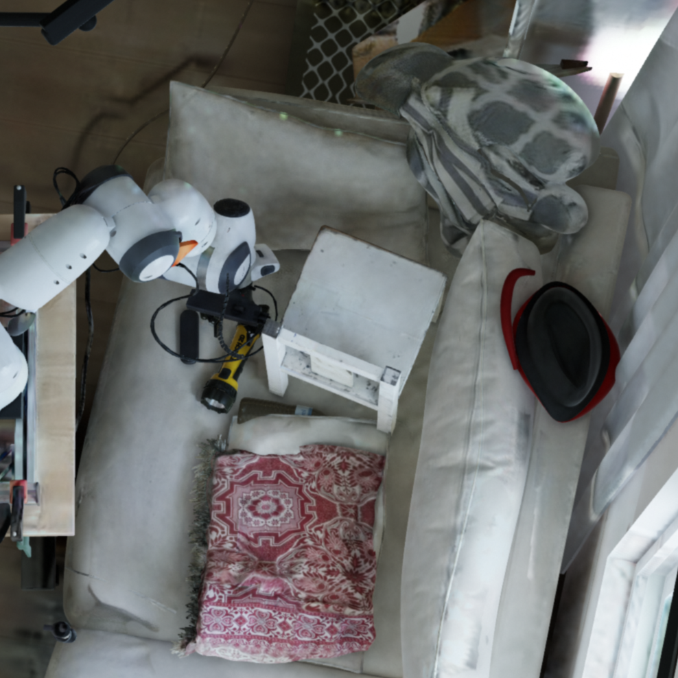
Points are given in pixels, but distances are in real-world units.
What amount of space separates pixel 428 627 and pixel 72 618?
2.562ft

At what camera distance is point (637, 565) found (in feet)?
13.76

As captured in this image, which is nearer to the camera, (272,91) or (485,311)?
(485,311)

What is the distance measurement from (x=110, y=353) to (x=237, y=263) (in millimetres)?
501

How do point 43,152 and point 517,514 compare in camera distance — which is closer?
point 517,514

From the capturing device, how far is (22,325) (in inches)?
165.12

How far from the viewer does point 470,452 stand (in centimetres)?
436.9

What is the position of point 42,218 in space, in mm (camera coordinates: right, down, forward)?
(-560, -228, 4458)

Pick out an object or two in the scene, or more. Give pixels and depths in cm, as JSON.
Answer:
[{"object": "white pillow", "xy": [351, 432], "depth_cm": 469.1}, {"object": "white chair", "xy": [378, 315], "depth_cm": 450.9}, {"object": "red patterned cushion", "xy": [261, 587], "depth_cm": 449.6}, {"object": "grey patterned blanket", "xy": [549, 118], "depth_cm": 447.4}, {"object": "red curved strip", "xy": [513, 274], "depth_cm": 438.0}]

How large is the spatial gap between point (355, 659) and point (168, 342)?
0.73m

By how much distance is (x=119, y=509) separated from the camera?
4.62 metres

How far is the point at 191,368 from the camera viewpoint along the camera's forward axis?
15.442ft

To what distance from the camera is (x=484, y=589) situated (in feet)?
14.04

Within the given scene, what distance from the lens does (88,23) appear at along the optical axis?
405.5cm

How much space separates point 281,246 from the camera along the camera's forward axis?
4.77 m

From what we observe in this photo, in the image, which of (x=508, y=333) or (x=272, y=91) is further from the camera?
(x=272, y=91)

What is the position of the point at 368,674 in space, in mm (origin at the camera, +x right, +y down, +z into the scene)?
(59, 665, 4677)

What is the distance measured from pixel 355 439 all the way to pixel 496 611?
0.55 metres
